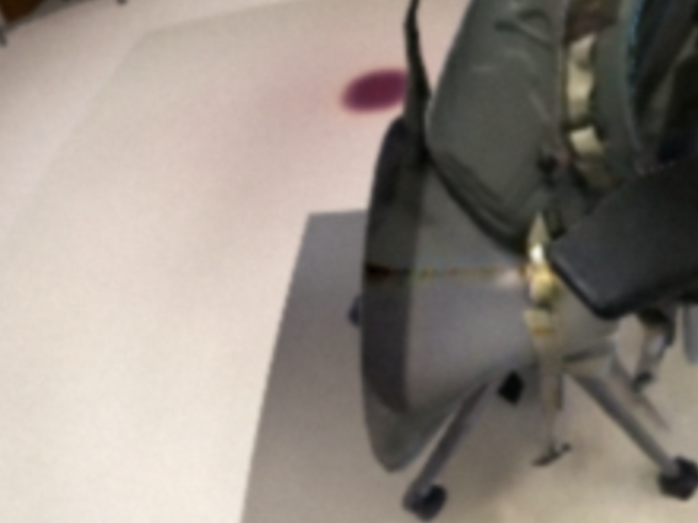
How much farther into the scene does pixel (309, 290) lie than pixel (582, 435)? 384 millimetres
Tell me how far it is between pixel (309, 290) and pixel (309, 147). 497 millimetres
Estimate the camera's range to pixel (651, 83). 463 millimetres
